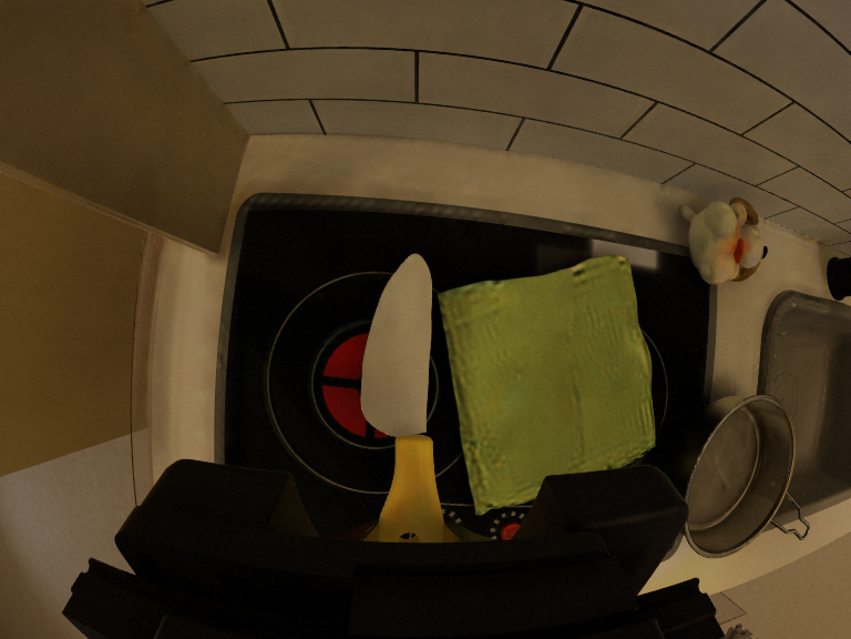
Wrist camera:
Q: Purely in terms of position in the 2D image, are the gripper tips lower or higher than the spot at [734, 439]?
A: lower
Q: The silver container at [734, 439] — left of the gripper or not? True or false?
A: false
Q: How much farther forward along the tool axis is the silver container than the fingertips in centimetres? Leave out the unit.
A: 3.5
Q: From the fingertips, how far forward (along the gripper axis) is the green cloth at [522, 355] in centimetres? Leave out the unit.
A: 5.3
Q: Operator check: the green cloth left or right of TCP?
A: right
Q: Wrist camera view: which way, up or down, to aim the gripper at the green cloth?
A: up
